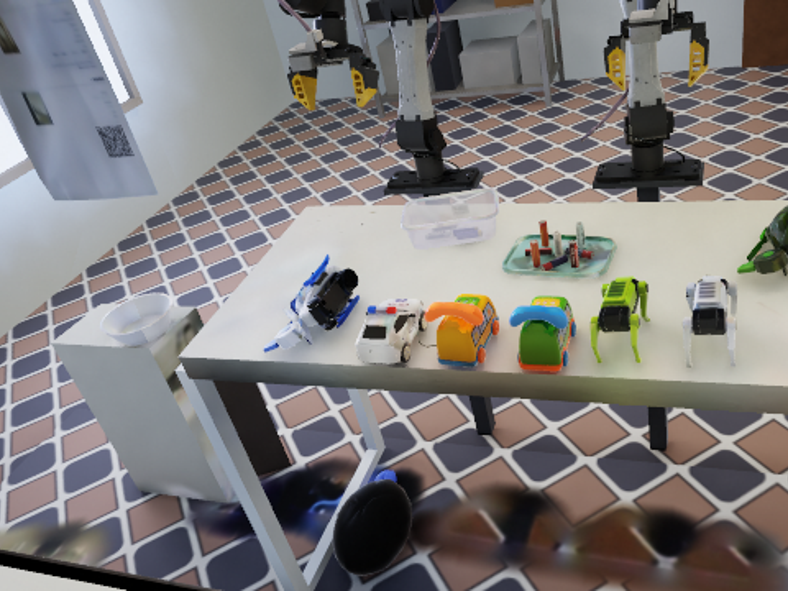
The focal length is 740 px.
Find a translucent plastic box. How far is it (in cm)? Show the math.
Location: (455, 212)
Edges: (402, 226), (498, 212)
Span in the image = sqrt((498 - 402)^2 + (226 - 212)^2) = 97 px
Real span ≈ 18.0 cm
Depth = focal length * real span / span in the image = 740 * 18.0 / 97 = 137.3 cm
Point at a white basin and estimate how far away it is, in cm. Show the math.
Location: (143, 319)
Edges: (106, 333), (172, 307)
Span in the image = sqrt((172 - 106)^2 + (333 - 307)^2) = 71 px
Real span ≈ 16.0 cm
Depth = focal length * real span / span in the image = 740 * 16.0 / 71 = 166.8 cm
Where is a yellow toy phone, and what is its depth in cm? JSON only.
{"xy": [460, 330], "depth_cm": 104.7}
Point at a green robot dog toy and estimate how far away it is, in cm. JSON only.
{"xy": [616, 319], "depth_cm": 99.7}
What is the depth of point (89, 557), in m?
1.92
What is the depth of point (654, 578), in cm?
158.0
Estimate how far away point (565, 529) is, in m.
1.73
